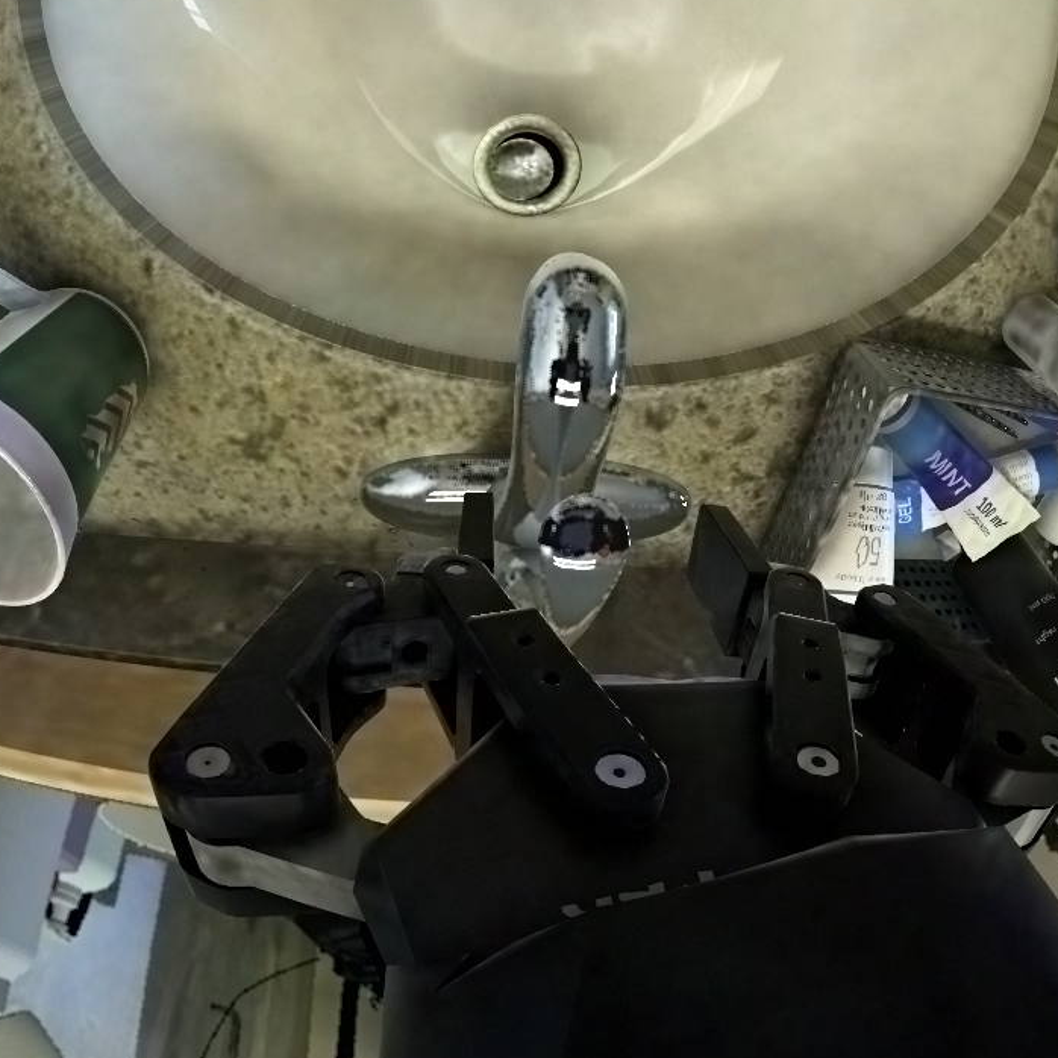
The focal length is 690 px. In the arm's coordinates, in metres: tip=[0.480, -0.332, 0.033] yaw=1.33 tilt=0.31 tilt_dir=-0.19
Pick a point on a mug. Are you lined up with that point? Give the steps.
Mug: pixel (43, 440)
Going straight down, the gripper lands at: (590, 520)
Error right in the image ≈ -0.170 m
Error up in the image ≈ -0.001 m
Image right, in the arm's axes = (cos(yaw), sin(yaw)) = (cos(1.33), sin(1.33)) = (0.238, 0.971)
Image up, in the arm's axes = (-sin(yaw), cos(yaw)) = (-0.971, 0.238)
Move = error right × image right + error up × image up = -0.170 × (0.238, 0.971) + (-0.001) × (-0.971, 0.238) = (-0.039, -0.165) m
Target = tip + move = (0.480, -0.332) + (-0.039, -0.165) = (0.441, -0.497) m
Distance to move = √((-0.039)² + (-0.165)²) = 0.170 m
Lined up (within 0.02 m)? 0.170 ≥ 0.02, so no
